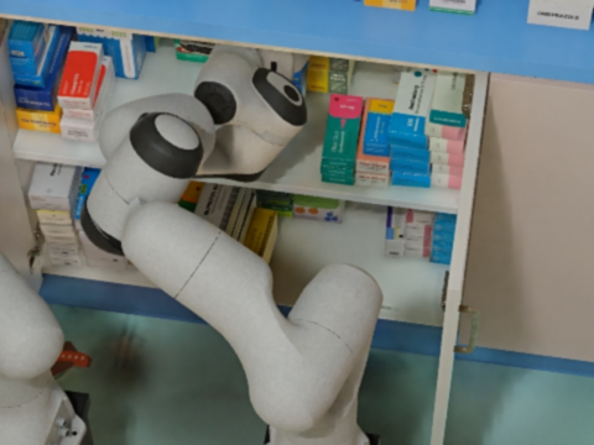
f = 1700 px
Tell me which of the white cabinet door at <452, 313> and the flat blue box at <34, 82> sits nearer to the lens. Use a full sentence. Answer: Out of the white cabinet door at <452, 313> and the flat blue box at <34, 82>, closest to the camera is the white cabinet door.
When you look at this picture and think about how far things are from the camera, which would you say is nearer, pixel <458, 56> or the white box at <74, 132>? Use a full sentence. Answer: Weighing pixel <458, 56> against the white box at <74, 132> for camera distance, the nearer is pixel <458, 56>.
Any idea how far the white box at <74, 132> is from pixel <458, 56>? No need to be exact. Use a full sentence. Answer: The Euclidean distance from the white box at <74, 132> to pixel <458, 56> measures 0.7 m.
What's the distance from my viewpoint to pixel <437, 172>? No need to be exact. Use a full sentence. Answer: The scene depth at pixel <437, 172> is 2.8 m.
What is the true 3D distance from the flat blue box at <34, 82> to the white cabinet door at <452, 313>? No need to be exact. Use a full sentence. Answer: The flat blue box at <34, 82> and the white cabinet door at <452, 313> sit about 0.9 m from each other.
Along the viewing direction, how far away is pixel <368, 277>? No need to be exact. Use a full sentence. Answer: Looking through the camera, pixel <368, 277> is about 2.3 m away.
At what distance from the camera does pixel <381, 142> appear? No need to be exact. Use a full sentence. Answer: Pixel <381, 142> sits 2.8 m from the camera.
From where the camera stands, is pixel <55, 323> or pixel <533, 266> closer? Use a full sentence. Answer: Of pixel <55, 323> and pixel <533, 266>, the camera is closer to pixel <55, 323>.
